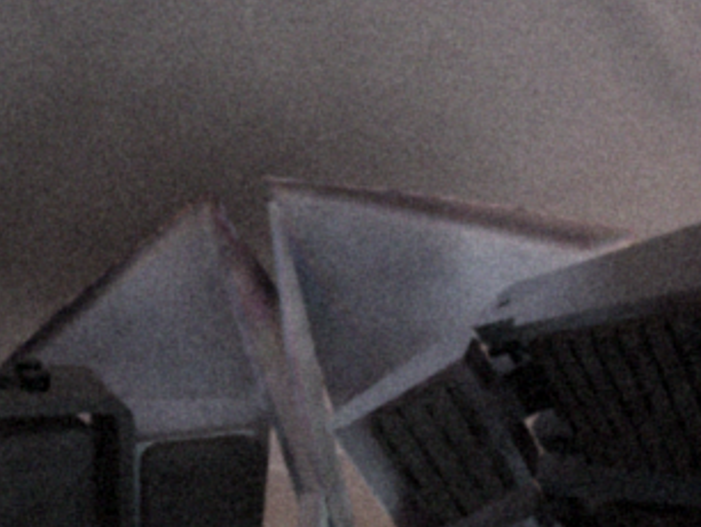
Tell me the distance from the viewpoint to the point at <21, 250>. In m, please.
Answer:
0.157
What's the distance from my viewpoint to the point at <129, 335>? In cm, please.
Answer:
10.7
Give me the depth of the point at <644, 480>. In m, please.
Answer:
0.071
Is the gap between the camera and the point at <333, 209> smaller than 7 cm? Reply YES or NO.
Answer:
NO
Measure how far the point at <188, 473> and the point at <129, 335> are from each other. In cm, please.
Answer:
4.5
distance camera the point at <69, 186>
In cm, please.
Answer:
14.6
